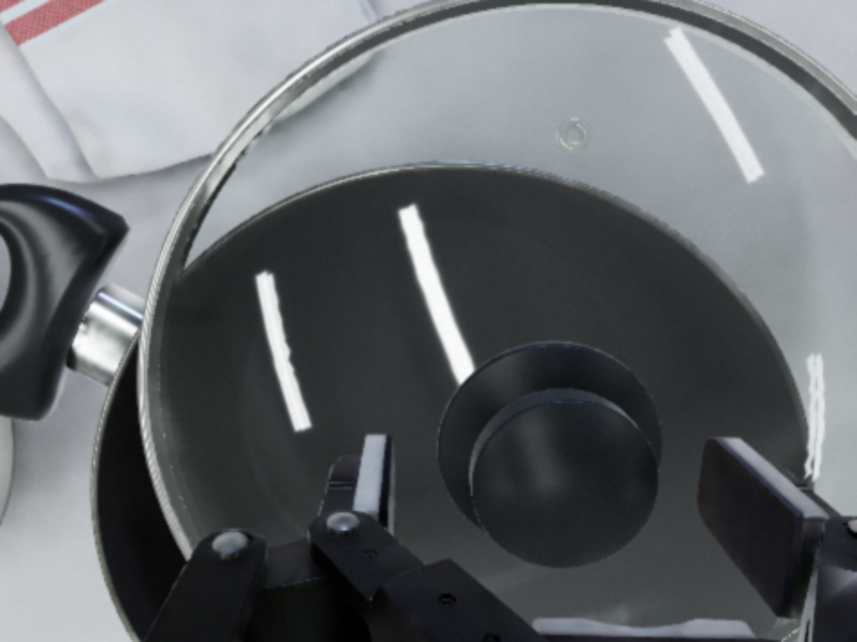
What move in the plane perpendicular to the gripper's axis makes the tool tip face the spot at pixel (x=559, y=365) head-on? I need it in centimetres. 0.6 cm right, then 2.1 cm up.
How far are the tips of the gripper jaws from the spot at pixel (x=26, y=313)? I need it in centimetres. Approx. 16.4 cm.
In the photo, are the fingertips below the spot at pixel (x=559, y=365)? Yes.
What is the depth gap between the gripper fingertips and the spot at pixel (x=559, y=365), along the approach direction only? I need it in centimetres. Approx. 1.1 cm.
